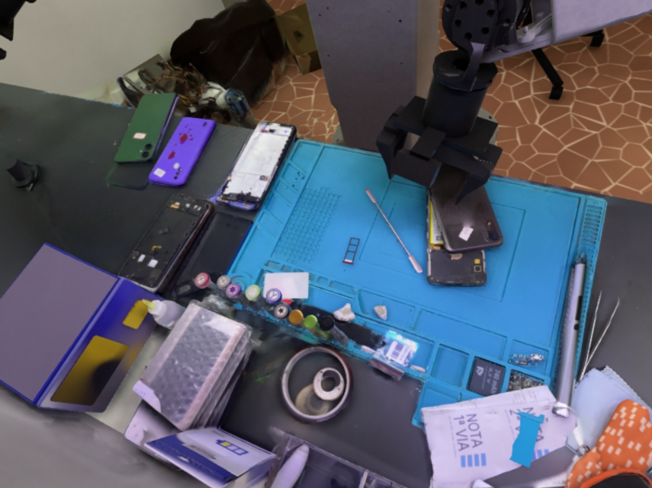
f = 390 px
**What's the camera depth reading for the orange patterned fabric located at 629,447? I need it in centimeters. Roughly is fine.**
38 cm

**What's the camera depth reading for the black phone screen located at 223,250? I need it in centimeters. Roughly is fine.**
60 cm

**What's the camera depth reading for the grey electric screwdriver located at 575,338? I need it in centimeters. Roughly is fine.**
43 cm

**What's the camera depth reading for pixel 508,66? I need it in centimeters. Roughly is fine.**
170 cm

**What's the camera depth reading for pixel 464,457? I need it in centimeters. Roughly is fine.**
42 cm

**What's the camera depth reading for the blue box located at 96,334? I need it in centimeters. Roughly is fine.**
47 cm

